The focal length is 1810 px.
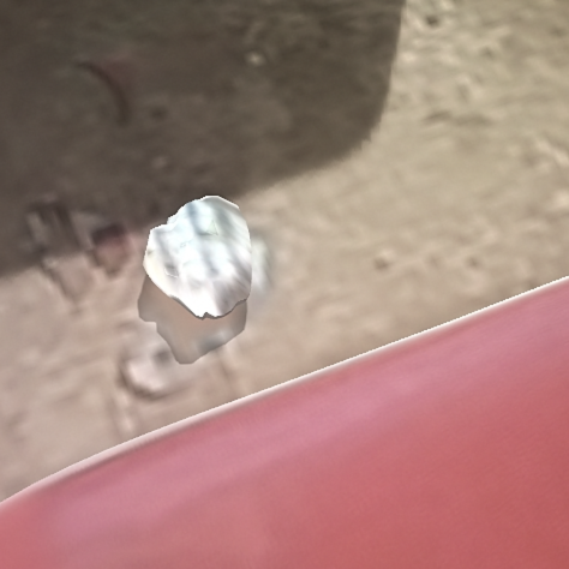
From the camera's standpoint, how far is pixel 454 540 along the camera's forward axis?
1.04m

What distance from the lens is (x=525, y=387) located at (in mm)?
1086

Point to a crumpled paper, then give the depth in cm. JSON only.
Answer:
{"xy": [220, 274], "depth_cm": 115.2}

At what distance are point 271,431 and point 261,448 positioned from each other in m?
0.01

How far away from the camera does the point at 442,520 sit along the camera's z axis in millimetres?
1044

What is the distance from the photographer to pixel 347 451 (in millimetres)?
1066

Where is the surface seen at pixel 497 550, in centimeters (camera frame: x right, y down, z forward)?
(12.2, 15.3, 103.8)

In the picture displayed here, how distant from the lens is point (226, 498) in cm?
105.1

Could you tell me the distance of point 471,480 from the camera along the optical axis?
1.06m

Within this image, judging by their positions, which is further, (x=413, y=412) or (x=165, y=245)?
(x=165, y=245)

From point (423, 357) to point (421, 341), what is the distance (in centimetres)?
1.6

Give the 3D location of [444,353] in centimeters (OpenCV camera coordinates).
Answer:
(9.8, 4.2, 110.7)

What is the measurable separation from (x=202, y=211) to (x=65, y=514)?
0.746 ft

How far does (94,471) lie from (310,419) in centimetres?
13.2

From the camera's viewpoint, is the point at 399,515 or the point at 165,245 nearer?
the point at 399,515

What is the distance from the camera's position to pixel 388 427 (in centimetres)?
107.5

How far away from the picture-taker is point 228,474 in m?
1.06
